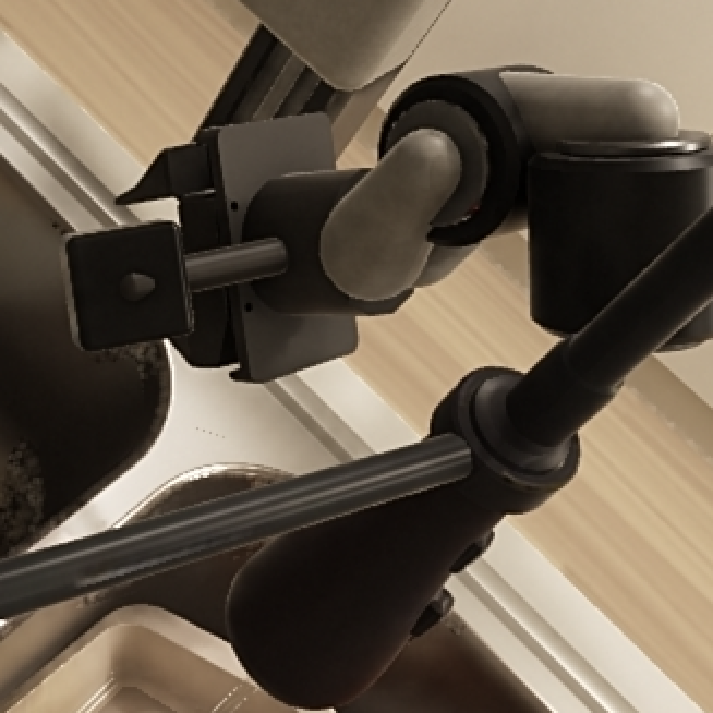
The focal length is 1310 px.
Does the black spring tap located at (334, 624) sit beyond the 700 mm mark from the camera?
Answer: No
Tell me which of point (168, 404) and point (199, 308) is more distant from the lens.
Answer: Point (168, 404) is the more distant one.
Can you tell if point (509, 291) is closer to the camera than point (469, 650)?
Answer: No
